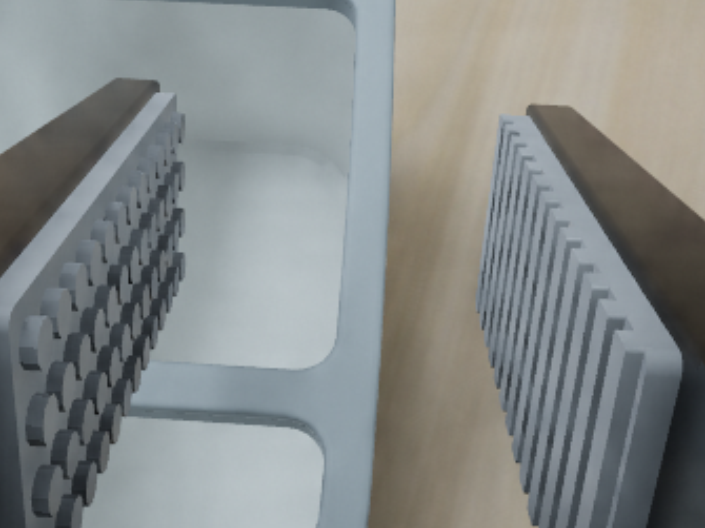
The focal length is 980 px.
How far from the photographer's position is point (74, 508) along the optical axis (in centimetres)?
6.5

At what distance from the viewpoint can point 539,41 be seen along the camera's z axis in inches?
11.84

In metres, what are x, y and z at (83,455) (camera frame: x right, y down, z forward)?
(-0.020, 0.014, 0.070)

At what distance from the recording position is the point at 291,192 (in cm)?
27.4

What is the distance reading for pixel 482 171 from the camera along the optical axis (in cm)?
28.0

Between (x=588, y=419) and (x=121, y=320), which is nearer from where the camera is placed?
(x=588, y=419)

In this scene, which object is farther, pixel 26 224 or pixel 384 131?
pixel 384 131

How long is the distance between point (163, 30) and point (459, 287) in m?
0.102

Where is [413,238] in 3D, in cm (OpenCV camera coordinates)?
(1.7, -0.7, 27.1)

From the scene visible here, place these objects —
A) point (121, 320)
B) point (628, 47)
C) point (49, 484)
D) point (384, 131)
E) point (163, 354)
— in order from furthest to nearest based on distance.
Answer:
1. point (628, 47)
2. point (163, 354)
3. point (384, 131)
4. point (121, 320)
5. point (49, 484)

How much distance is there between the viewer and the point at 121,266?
76mm

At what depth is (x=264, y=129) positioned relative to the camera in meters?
0.273

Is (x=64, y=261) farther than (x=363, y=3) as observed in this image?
No

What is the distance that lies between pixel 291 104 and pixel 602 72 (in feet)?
0.322

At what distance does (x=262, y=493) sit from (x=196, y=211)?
8.1cm

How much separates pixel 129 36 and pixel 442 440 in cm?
12.7

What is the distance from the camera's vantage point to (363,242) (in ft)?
0.471

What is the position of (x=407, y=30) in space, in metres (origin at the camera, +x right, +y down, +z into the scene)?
(0.017, -0.071, 0.302)

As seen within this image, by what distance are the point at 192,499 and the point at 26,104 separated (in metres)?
0.101

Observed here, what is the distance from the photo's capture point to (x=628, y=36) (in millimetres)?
302

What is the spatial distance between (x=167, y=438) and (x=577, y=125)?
172mm

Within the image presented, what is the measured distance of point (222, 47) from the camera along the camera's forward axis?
0.244 m

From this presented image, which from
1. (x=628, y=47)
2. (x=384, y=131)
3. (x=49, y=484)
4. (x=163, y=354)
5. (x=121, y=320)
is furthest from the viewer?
(x=628, y=47)
